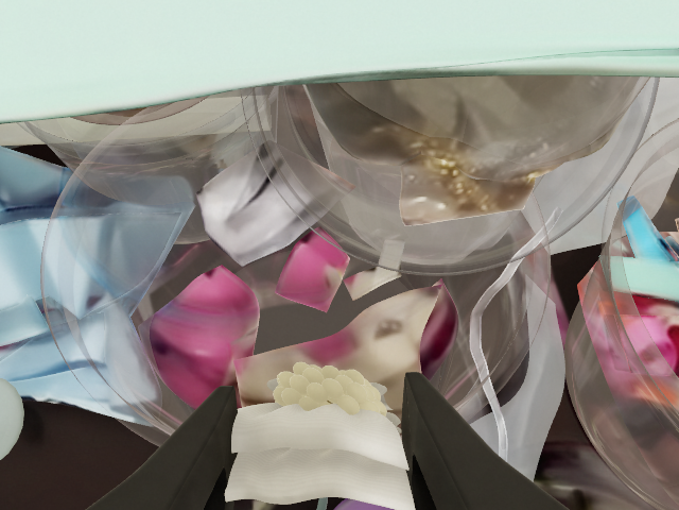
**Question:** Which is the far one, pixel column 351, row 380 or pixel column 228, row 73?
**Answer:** Pixel column 351, row 380

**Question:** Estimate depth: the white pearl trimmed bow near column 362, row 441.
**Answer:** 107 millimeters

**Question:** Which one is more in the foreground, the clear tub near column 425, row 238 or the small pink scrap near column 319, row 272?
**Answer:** The clear tub

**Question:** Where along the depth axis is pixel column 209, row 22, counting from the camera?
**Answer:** 110 millimeters

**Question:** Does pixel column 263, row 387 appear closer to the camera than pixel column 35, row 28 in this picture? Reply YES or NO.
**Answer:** NO

